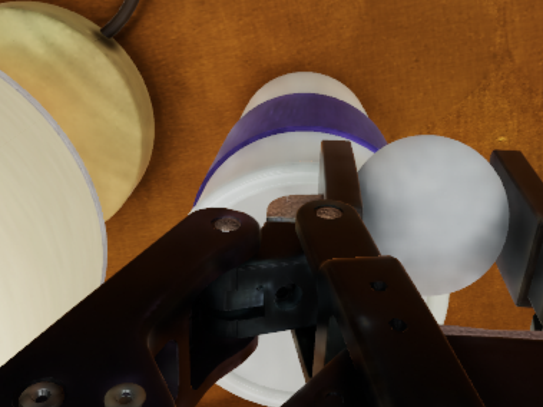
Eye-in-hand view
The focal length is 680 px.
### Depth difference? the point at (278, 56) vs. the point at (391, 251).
0.199 meters behind.

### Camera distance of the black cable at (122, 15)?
Depth: 0.326 meters.

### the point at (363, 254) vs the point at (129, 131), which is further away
The point at (129, 131) is further away.

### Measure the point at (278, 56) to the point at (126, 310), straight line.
0.263 meters or so.

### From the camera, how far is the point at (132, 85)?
About 0.328 meters from the camera.

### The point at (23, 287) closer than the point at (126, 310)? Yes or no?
no

